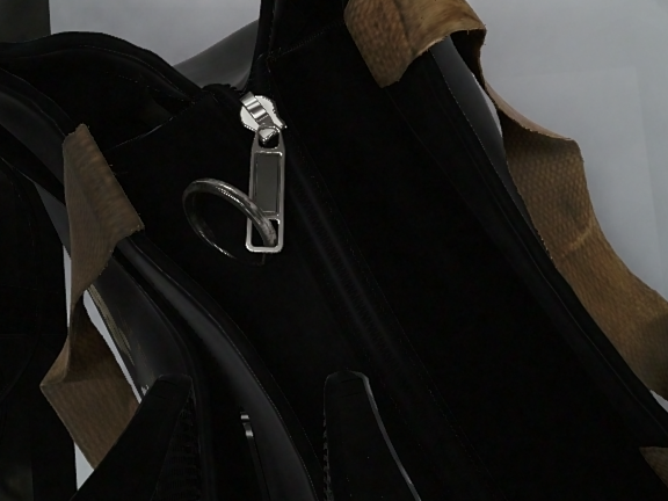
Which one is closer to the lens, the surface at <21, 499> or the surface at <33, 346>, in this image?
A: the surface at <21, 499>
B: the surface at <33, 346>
B
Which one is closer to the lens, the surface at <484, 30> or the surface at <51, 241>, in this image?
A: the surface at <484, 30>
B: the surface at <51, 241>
A
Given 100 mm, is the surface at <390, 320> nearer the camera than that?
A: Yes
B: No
B
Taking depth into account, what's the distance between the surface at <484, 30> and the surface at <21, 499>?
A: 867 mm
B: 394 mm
A
